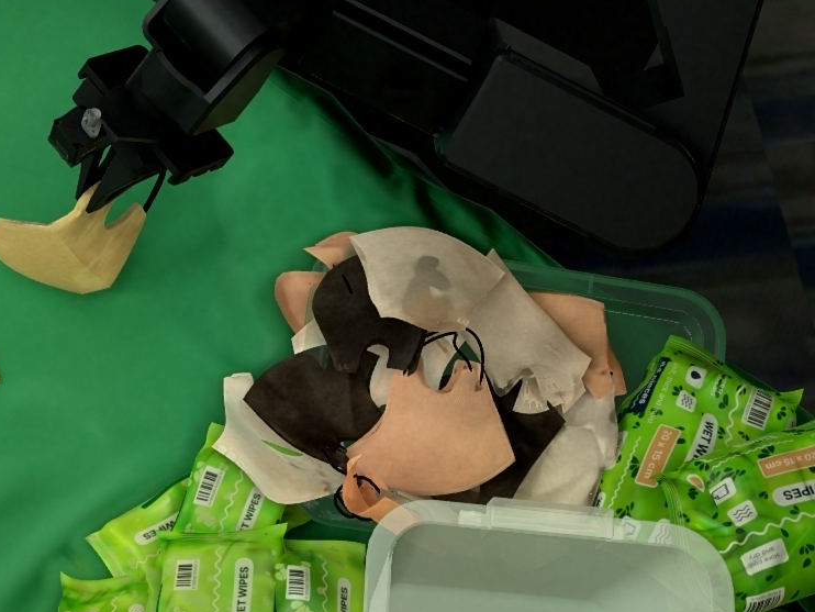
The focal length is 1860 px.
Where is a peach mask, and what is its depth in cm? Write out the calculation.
Pixel: (467, 447)
Edges: (358, 439), (493, 400)
Apparent span = sqrt((493 - 358)^2 + (439 - 400)^2) = 141 px
True span: about 10.4 cm
Depth = focal length * true span / apparent span = 1860 * 10.4 / 141 = 137.2 cm
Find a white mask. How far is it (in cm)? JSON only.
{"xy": [524, 326], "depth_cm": 141.1}
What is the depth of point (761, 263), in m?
2.289
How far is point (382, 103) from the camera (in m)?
1.241
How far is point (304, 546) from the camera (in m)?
1.326
